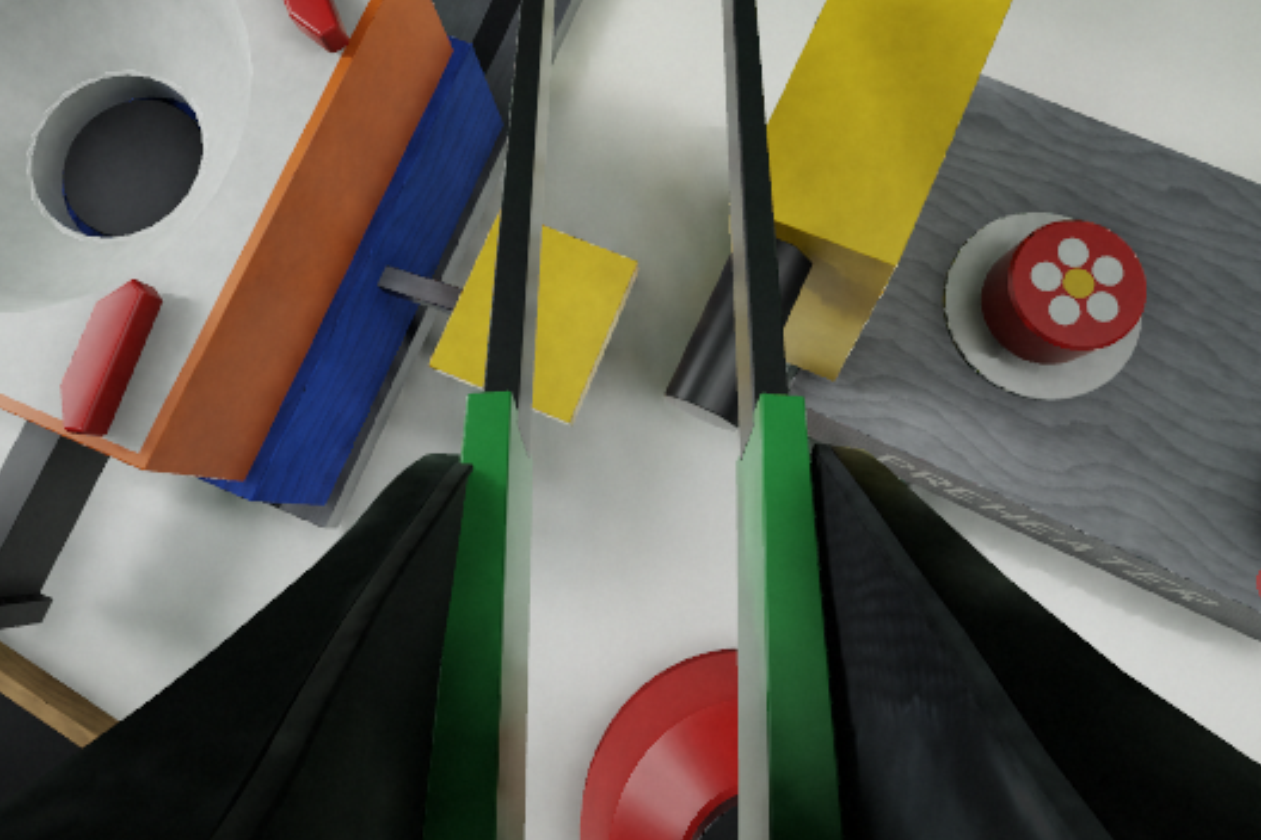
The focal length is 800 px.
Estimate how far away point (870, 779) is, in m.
0.063
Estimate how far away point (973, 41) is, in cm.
14.6
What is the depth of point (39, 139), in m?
0.221
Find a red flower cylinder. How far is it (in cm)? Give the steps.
Location: (1044, 280)
Endpoints: (1032, 231), (1093, 352)
Apparent size = √((1093 − 1032)² + (352 − 231)²) = 136 px
Actual size ≈ 3.5 cm
Depth = focal length × actual size ÷ apparent size = 800 × 3.5 ÷ 136 = 20.6 cm
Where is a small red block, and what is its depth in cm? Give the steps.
Location: (101, 342)
Endpoints: (73, 433), (138, 282)
Apparent size = √((138 − 73)² + (433 − 282)²) = 164 px
Actual size ≈ 3.4 cm
Depth = focal length × actual size ÷ apparent size = 800 × 3.4 ÷ 164 = 16.6 cm
